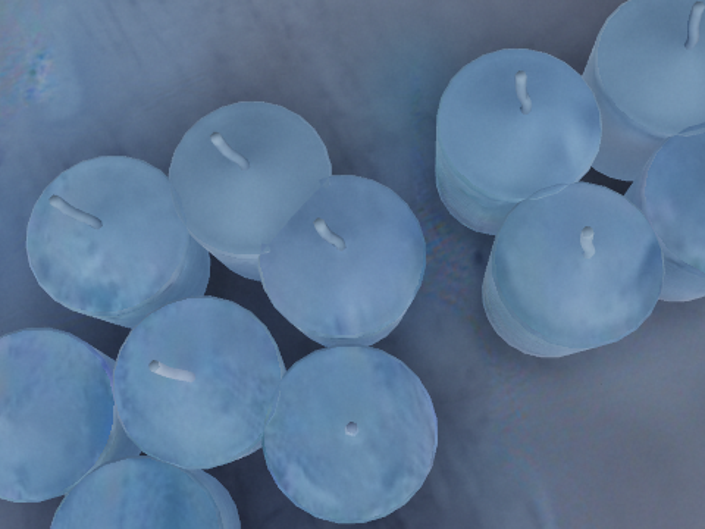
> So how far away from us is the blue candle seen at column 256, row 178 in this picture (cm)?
The camera is 19.4 centimeters from the blue candle seen at column 256, row 178.
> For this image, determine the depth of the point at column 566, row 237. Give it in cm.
I'd estimate 19.0 centimeters.
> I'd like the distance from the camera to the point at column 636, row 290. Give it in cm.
Maybe 19.1 centimeters.
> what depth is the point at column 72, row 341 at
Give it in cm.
Depth: 19.3 centimeters.
